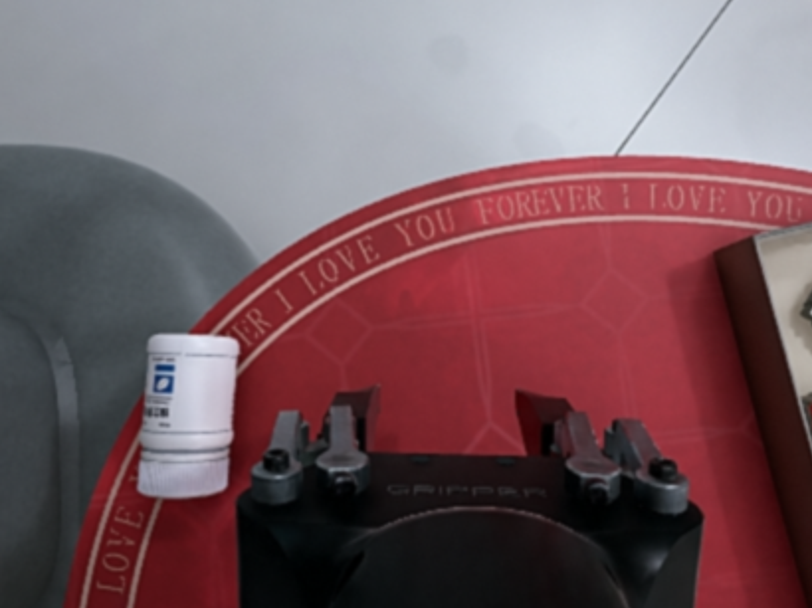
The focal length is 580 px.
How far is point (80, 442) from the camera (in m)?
0.45
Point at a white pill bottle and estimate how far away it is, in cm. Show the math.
Pixel: (177, 428)
Opposite edges: (181, 498), (193, 334)
Size in pixels = √((193 - 181)² + (498 - 334)²) = 164 px
Physical size ≈ 7.1 cm
Distance = focal length × physical size / size in pixels = 580 × 7.1 / 164 = 25.1 cm
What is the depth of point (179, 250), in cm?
47.7
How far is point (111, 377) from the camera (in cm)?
45.5
